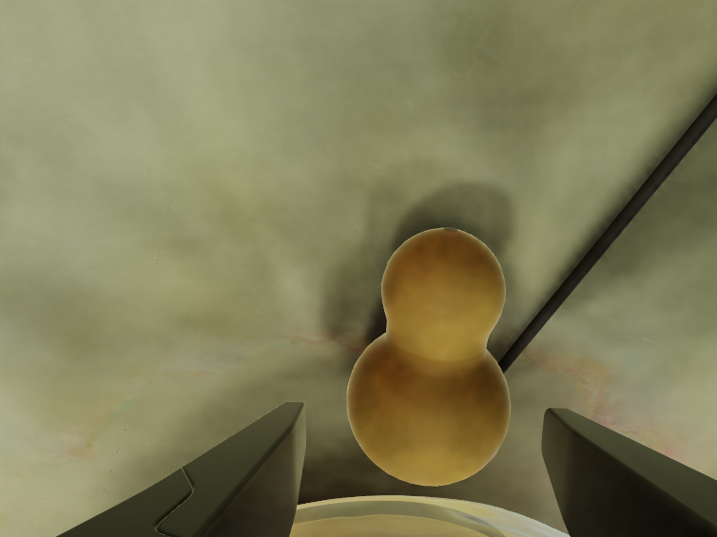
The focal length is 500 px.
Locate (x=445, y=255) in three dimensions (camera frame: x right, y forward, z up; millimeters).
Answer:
(15, 88, 2)

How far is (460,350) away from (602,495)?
0.031 meters

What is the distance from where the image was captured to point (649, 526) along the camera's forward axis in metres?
0.068

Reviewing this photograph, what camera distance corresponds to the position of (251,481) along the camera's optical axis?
69 mm

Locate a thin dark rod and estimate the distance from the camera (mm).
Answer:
(712, 110), 92 mm

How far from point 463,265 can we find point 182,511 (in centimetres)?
5.7

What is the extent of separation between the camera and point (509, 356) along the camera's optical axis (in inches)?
4.92

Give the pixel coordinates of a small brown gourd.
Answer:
(415, 382)

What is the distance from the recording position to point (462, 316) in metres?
0.087

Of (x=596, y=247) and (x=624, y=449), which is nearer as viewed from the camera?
(x=624, y=449)

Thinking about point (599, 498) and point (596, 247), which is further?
point (596, 247)

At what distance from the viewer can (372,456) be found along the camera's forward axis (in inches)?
3.94

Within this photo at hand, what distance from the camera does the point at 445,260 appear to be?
8.8 centimetres

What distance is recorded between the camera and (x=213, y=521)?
2.29 inches

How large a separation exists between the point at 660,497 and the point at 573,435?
2.2cm

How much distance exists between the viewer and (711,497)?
64mm

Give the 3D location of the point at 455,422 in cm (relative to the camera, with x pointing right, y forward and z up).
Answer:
(1.8, 9.2, -2.8)
